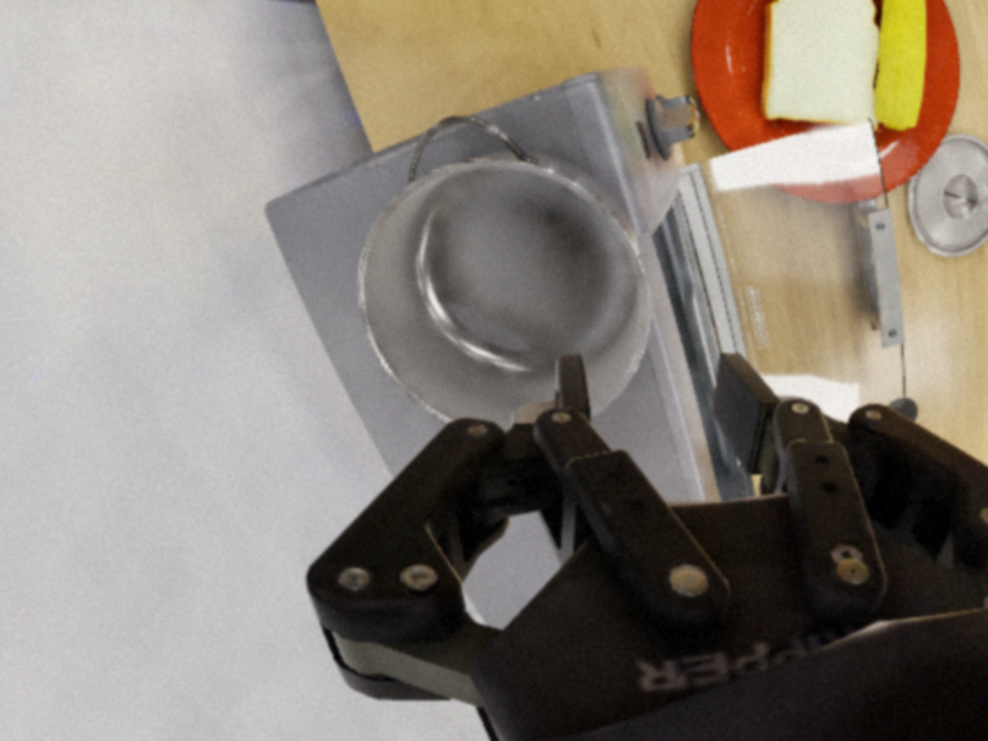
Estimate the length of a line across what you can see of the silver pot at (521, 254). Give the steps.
True span ~ 12.0 cm
Opposite edges: (373, 226), (640, 359)
Apparent span = sqrt((640 - 373)**2 + (359 - 226)**2) = 298 px
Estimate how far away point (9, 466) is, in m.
0.179
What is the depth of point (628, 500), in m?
0.086
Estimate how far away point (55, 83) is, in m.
0.248
